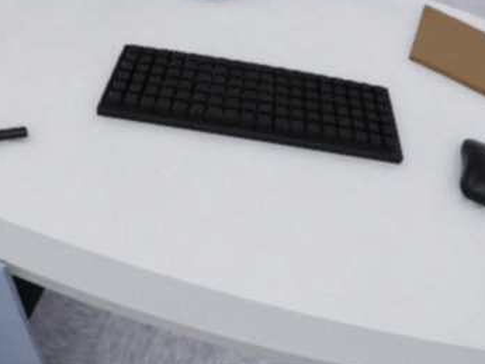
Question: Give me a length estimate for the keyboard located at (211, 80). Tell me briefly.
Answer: It comes to about 35.2 centimeters.

